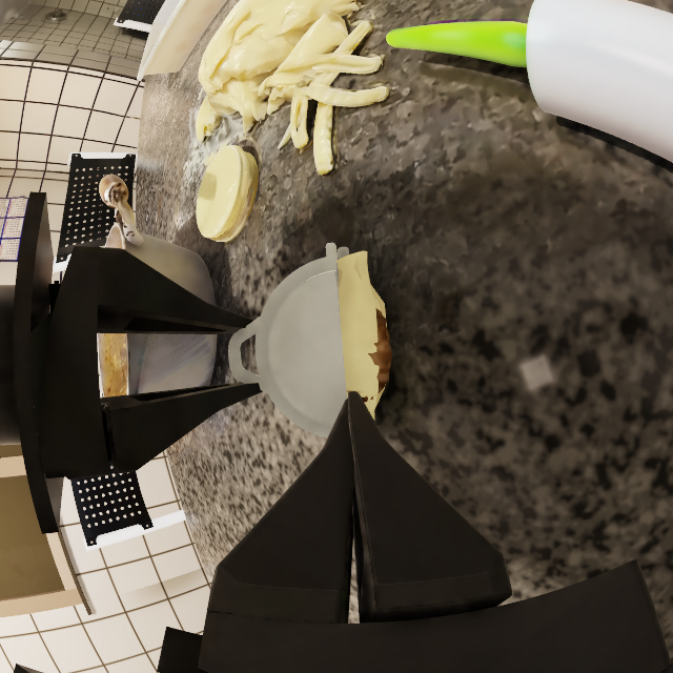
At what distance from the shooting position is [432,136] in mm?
131

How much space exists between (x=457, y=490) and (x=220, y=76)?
0.310 m

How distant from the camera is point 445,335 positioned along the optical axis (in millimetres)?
134

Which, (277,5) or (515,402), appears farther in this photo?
(277,5)

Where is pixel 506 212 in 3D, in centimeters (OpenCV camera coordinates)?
(6.4, -4.7, 11.3)

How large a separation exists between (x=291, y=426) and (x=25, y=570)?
5.221ft

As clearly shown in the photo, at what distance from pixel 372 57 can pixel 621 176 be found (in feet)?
0.484

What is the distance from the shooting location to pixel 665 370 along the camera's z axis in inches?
2.93

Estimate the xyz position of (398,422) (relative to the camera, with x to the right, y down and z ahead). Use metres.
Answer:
(0.028, 0.039, 0.151)

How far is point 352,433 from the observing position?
0.079m

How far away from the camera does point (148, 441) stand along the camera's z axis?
9.1cm

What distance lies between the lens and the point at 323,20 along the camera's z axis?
152mm

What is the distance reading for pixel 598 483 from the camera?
0.292ft

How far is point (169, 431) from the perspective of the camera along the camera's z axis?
99mm

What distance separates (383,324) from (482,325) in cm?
3.9

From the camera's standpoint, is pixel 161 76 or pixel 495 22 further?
pixel 161 76

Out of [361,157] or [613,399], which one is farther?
[361,157]
